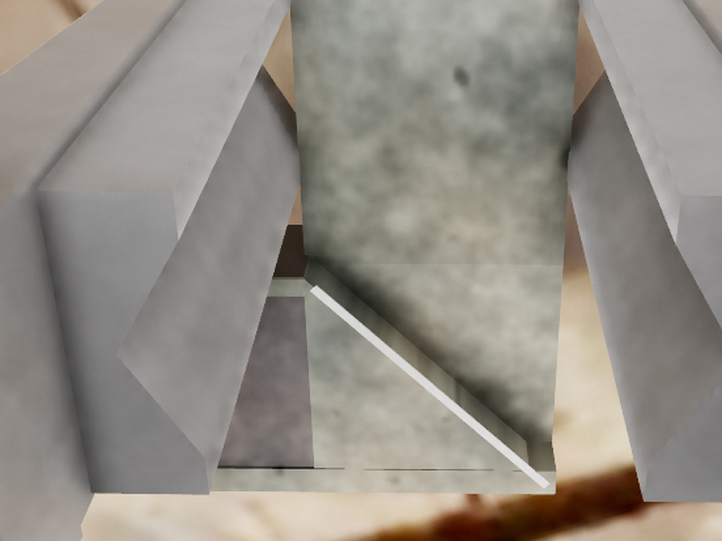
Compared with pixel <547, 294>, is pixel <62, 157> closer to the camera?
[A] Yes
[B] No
[A] Yes
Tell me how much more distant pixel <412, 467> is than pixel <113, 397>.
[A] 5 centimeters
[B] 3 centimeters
[A] 5 centimeters
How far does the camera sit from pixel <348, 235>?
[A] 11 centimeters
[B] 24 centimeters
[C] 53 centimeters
[A] 11 centimeters
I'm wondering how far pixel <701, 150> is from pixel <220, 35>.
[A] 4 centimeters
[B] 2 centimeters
[A] 4 centimeters
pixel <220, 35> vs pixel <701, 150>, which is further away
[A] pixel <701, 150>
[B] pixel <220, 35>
[B] pixel <220, 35>
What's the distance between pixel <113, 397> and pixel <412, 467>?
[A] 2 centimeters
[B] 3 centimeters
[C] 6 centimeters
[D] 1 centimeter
[C] 6 centimeters
